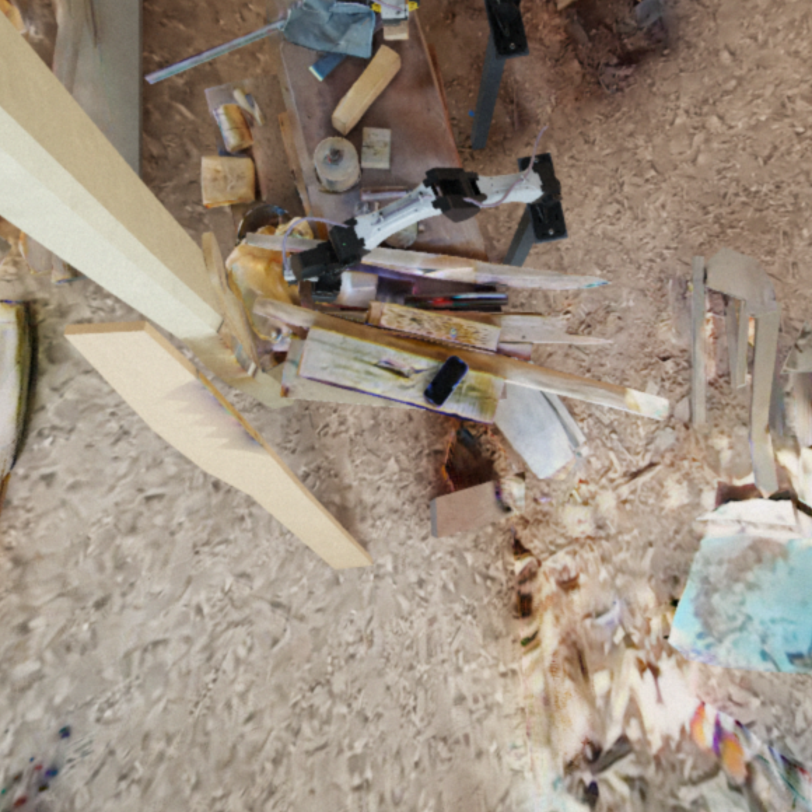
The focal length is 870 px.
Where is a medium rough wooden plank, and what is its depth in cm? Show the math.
Pixel: (401, 318)
Opposite edges: (366, 310), (499, 338)
Size in pixels = sqrt((499 - 366)**2 + (338 - 310)**2) = 136 px
Actual size ~ 31.2 cm
Depth = focal length * actual size / size in pixels = 870 * 31.2 / 136 = 199.6 cm
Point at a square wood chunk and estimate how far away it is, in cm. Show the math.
Pixel: (220, 171)
Opposite edges: (201, 182), (254, 182)
Size in pixels = 254 - 201 = 53 px
Actual size ~ 13.0 cm
Depth = focal length * actual size / size in pixels = 870 * 13.0 / 53 = 213.4 cm
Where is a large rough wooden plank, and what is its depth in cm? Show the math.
Pixel: (403, 378)
Opposite edges: (302, 351), (498, 404)
Size in pixels = sqrt((498 - 302)**2 + (404 - 351)**2) = 203 px
Actual size ~ 45.3 cm
Depth = focal length * actual size / size in pixels = 870 * 45.3 / 203 = 194.1 cm
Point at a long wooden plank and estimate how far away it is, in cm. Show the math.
Pixel: (647, 409)
Opposite edges: (254, 303), (667, 411)
Size in pixels = sqrt((667 - 254)**2 + (411 - 303)**2) = 427 px
Actual size ~ 96.7 cm
Depth = focal length * actual size / size in pixels = 870 * 96.7 / 427 = 197.0 cm
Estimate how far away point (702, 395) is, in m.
2.830
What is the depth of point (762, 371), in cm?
258.7
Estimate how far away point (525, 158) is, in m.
2.073
